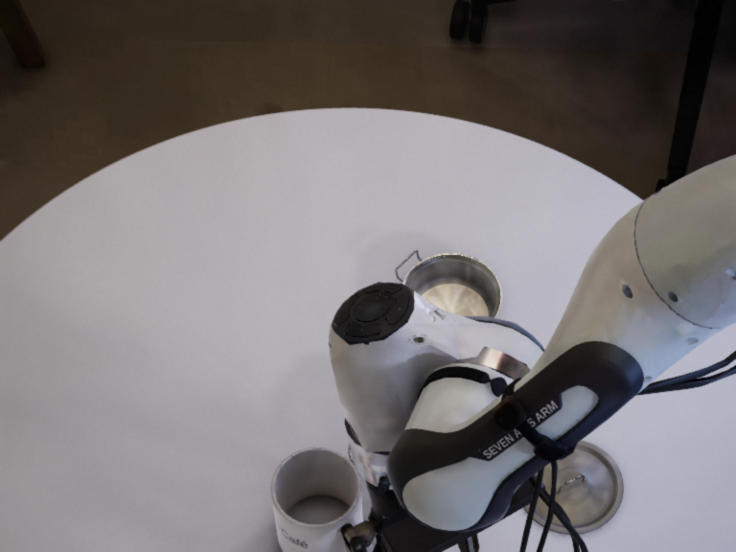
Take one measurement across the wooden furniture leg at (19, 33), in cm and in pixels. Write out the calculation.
Physical size ≈ 4.0 cm
Edges: (7, 40), (32, 28)
Apparent size = sqrt((32 - 7)^2 + (40 - 28)^2) = 28 px
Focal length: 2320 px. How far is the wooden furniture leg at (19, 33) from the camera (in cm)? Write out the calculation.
Depth = focal length * physical size / apparent size = 2320 * 4.0 / 28 = 331.4 cm
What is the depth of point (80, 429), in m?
2.258
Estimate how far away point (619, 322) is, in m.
1.664
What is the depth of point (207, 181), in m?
2.406
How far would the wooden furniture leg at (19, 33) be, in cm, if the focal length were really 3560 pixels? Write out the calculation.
Depth = focal length * physical size / apparent size = 3560 * 4.0 / 28 = 508.6 cm
